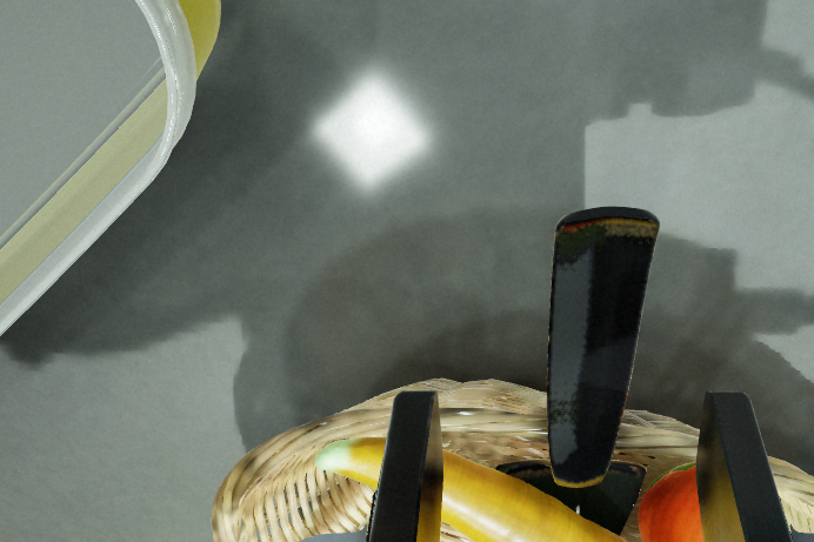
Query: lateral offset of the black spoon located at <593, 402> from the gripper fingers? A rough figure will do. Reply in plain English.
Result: 1 cm to the right to line up with the black spoon located at <593, 402>.
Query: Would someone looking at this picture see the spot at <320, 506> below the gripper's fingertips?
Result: Yes.
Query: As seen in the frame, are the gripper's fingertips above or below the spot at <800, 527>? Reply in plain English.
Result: In the frame, the gripper's fingertips are above the spot at <800, 527>.
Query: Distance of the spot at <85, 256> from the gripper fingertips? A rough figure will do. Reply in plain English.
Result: About 20 cm from the spot at <85, 256>.
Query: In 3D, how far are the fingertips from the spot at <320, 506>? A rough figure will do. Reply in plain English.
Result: About 18 cm straight-line.
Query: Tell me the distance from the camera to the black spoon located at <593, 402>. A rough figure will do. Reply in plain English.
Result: It's 21 cm away.
